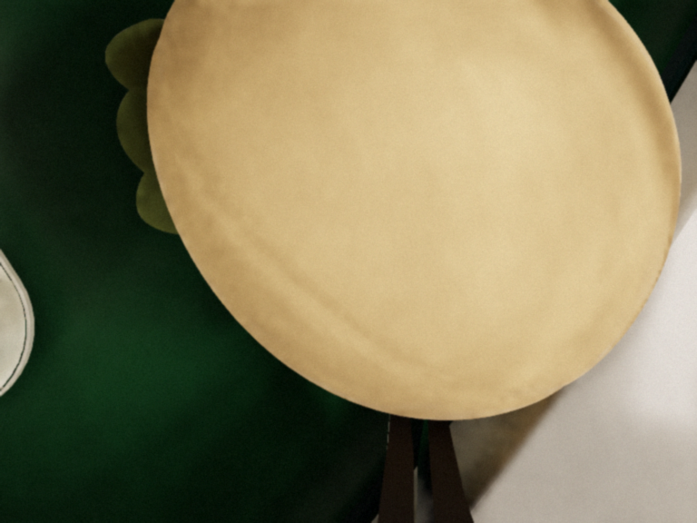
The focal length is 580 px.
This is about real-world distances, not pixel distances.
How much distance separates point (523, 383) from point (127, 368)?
99 mm

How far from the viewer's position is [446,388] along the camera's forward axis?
0.261 ft

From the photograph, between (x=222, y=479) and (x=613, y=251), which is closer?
(x=613, y=251)

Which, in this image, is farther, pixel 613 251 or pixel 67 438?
pixel 67 438

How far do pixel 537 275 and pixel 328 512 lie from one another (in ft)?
0.343

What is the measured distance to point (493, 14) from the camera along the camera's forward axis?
2.69 inches

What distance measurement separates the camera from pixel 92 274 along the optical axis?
0.455 ft

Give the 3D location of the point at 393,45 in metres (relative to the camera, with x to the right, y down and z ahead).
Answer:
(0.005, -0.025, 0.066)

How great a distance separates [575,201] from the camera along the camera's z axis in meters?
0.068

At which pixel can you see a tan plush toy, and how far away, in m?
(411, 213), 0.066 m

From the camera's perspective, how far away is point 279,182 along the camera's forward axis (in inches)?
2.71

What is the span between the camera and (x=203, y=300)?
142 millimetres

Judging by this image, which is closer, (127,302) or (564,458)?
(564,458)

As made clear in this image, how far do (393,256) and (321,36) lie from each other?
27mm

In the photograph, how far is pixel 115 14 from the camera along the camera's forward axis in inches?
5.40

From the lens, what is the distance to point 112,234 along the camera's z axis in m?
0.139

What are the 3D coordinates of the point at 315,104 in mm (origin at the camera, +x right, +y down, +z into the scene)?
(-4, -18, 66)
